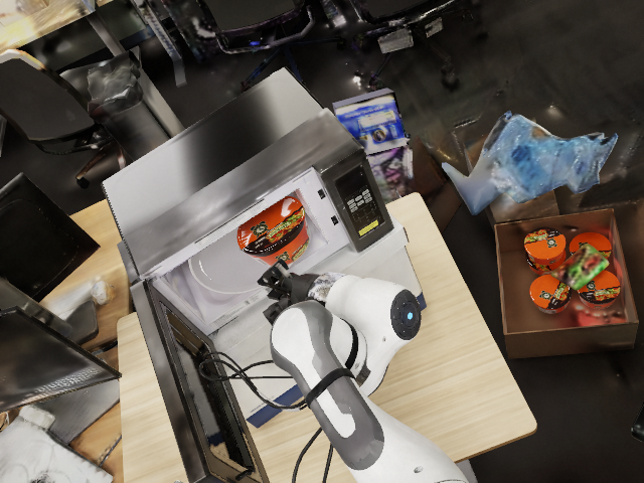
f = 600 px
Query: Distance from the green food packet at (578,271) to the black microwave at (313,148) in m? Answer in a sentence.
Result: Measured point to point, the black microwave at (313,148) and the green food packet at (578,271) are 1.43 m apart.
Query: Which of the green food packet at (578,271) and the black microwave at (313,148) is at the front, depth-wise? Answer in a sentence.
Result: Of the green food packet at (578,271) and the black microwave at (313,148), the camera is closer to the black microwave.
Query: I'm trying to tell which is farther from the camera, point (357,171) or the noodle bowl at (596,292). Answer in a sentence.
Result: Between point (357,171) and the noodle bowl at (596,292), the greater distance from the camera belongs to the noodle bowl at (596,292).
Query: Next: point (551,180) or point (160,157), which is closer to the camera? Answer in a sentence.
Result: Out of point (551,180) and point (160,157), closest to the camera is point (160,157).
